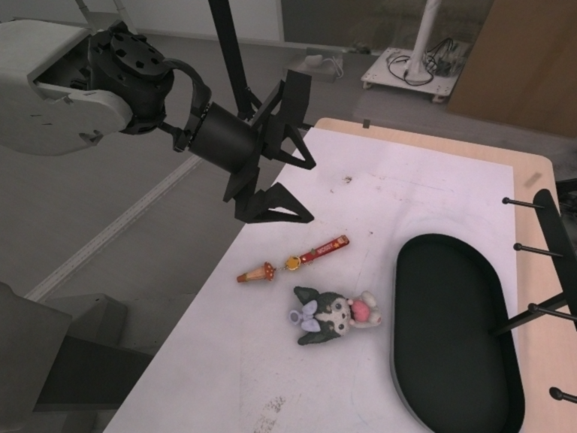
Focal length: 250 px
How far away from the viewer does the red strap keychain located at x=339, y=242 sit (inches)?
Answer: approximately 18.7 inches
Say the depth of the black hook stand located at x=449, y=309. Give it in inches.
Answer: approximately 15.7 inches
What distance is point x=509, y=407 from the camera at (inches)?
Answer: approximately 12.6 inches
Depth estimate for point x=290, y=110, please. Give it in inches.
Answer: approximately 8.1 inches
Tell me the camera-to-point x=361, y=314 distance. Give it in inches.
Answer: approximately 14.2 inches
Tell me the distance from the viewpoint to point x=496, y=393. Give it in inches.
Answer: approximately 13.0 inches
